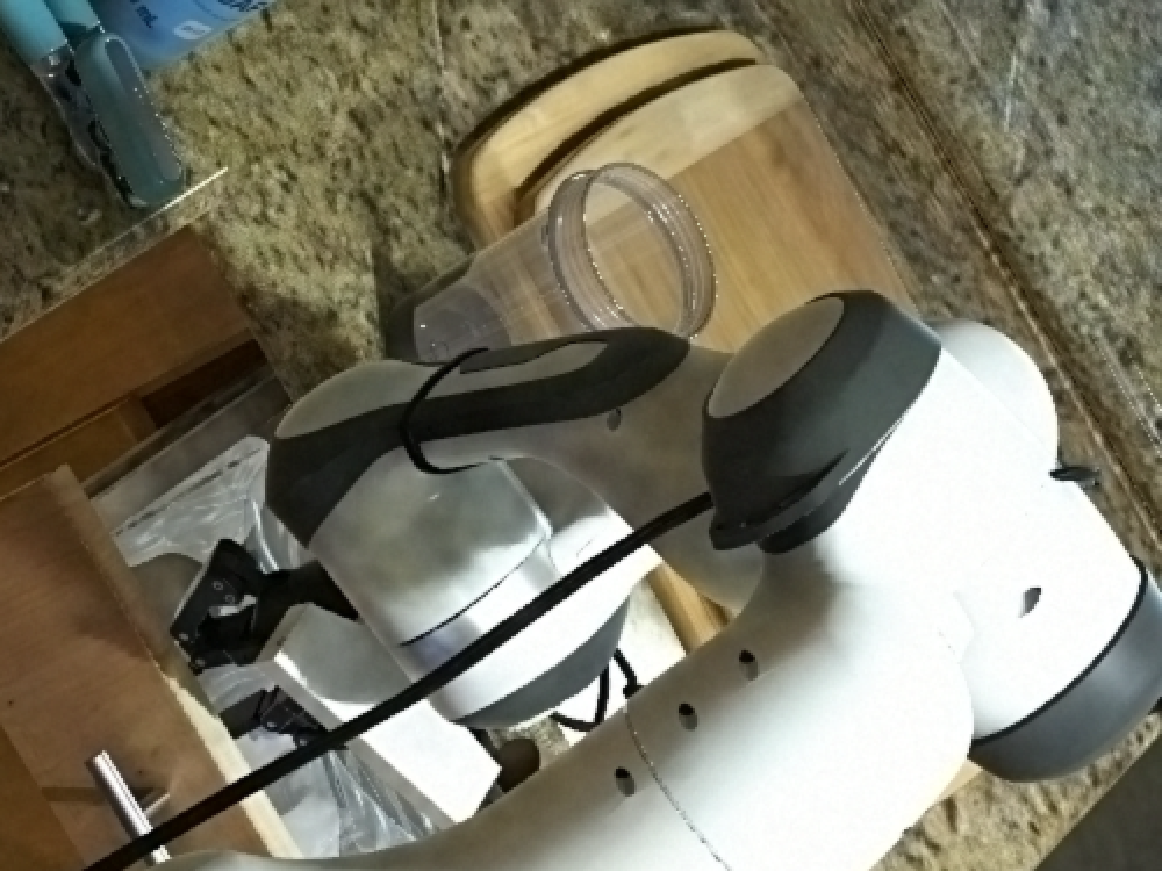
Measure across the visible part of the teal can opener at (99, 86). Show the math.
True size ≈ 4.4 cm
Endpoints: (60, 109), (136, 66)
Apparent size = √((136 − 60)² + (109 − 66)²) = 87 px
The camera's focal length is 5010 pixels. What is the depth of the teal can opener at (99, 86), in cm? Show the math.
Depth = focal length × true size ÷ apparent size = 5010 × 4.4 ÷ 87 = 253.4 cm
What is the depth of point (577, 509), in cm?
230.7
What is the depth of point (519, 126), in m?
2.707
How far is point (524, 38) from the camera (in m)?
2.764
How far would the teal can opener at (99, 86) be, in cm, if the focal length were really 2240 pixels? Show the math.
Depth = focal length × true size ÷ apparent size = 2240 × 4.4 ÷ 87 = 113.3 cm
